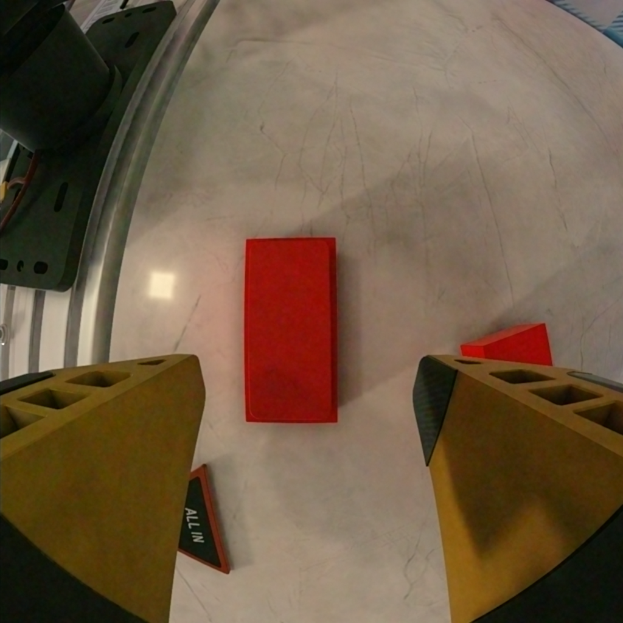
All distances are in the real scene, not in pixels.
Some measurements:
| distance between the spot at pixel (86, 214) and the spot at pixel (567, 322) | 24.0 cm. |
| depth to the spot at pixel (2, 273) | 11.2 cm. |
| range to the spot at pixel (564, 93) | 13.7 cm. |
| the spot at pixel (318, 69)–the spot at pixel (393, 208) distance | 9.0 cm. |
